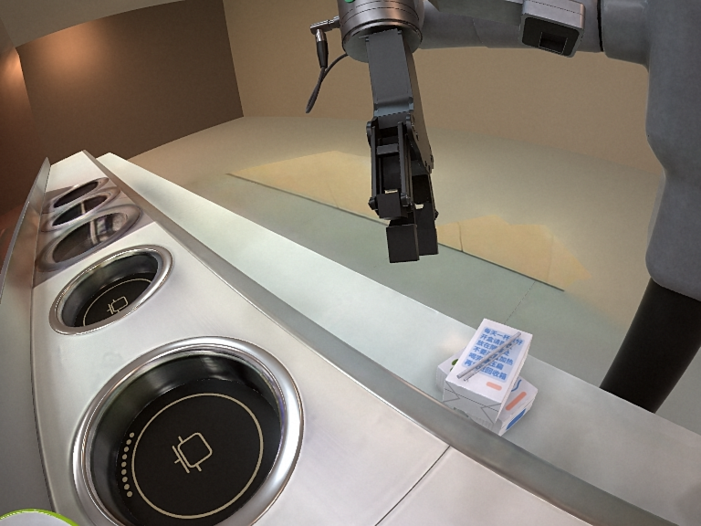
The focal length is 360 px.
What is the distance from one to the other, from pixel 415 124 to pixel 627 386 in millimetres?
560

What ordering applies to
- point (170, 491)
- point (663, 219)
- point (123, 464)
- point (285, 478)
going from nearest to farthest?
point (285, 478) < point (170, 491) < point (123, 464) < point (663, 219)

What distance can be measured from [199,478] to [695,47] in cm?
61.7

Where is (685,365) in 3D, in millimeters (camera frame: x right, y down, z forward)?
(504, 155, 364)

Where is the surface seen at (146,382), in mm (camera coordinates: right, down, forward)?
(-224, 131, 339)

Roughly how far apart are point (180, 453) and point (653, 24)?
645mm

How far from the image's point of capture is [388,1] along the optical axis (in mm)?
195

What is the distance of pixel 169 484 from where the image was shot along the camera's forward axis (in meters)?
0.260

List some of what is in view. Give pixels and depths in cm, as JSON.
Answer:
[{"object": "black burner", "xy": [224, 439], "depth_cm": 30.3}, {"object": "milk carton", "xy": [496, 344], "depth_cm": 36.1}]

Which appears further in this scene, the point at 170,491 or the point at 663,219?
the point at 663,219

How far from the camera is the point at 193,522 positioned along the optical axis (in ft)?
0.754

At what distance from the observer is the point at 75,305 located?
500 mm

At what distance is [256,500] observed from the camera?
0.698ft

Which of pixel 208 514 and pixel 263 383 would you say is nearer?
pixel 208 514

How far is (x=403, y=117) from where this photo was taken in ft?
0.646

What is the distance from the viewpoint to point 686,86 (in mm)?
213

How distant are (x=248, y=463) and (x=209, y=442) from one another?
49 millimetres

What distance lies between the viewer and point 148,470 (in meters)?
0.271
